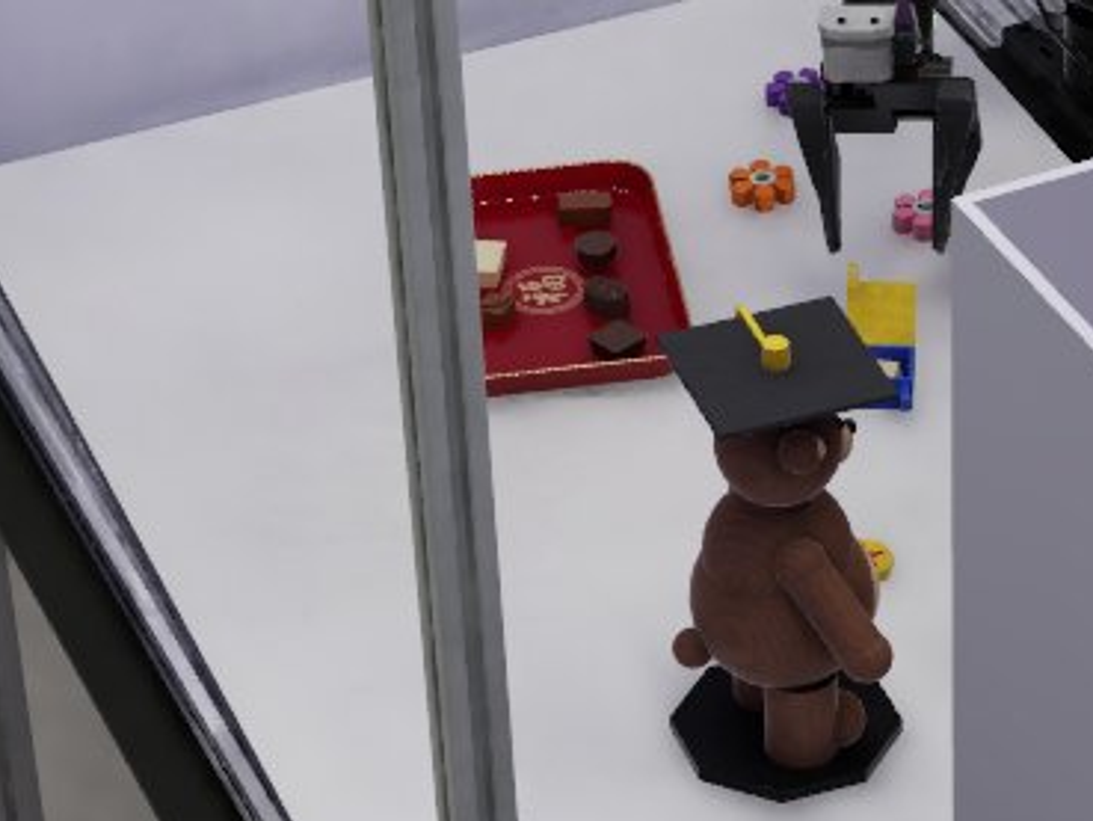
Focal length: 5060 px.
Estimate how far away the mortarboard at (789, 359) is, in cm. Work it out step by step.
Real span ≈ 10.6 cm
Endpoints: (681, 384), (864, 342)
Span in pixels = √((864 − 681)² + (384 − 342)²) = 188 px
Depth = focal length × real span / span in pixels = 5060 × 10.6 / 188 = 285.3 cm
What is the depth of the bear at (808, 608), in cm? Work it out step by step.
Real span ≈ 11.3 cm
Endpoints: (681, 630), (879, 596)
Span in pixels = √((879 − 681)² + (630 − 596)²) = 201 px
Depth = focal length × real span / span in pixels = 5060 × 11.3 / 201 = 284.5 cm
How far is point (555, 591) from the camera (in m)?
3.039
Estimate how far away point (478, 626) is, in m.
2.237
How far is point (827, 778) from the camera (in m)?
2.866
